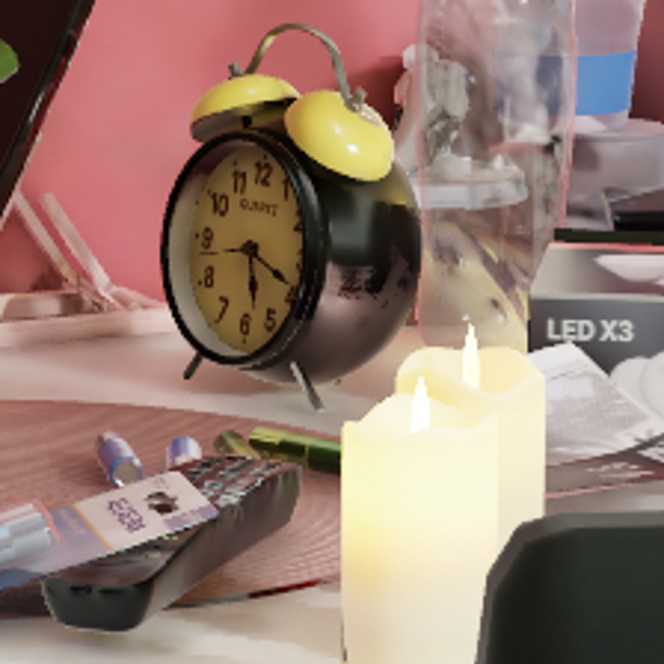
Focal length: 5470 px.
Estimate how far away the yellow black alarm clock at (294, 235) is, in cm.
238.5
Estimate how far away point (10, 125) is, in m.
2.518
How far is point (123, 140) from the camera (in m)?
2.607
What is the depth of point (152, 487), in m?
2.079
